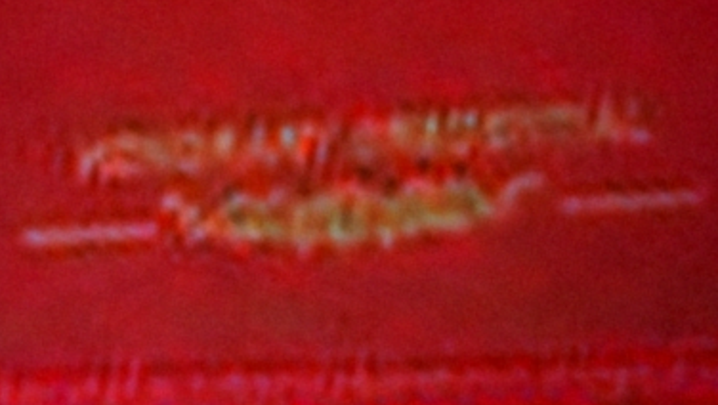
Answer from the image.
**How far from the camera would you say the spot at (377, 54) is? Give it in inches. No need to be exact.**
5 inches

**How far from the camera would you say the spot at (466, 130) is? Give it in inches. No need to be exact.**
5 inches

**How far from the camera would you say the spot at (134, 285) is? Give it in inches. No need to be exact.**
5 inches

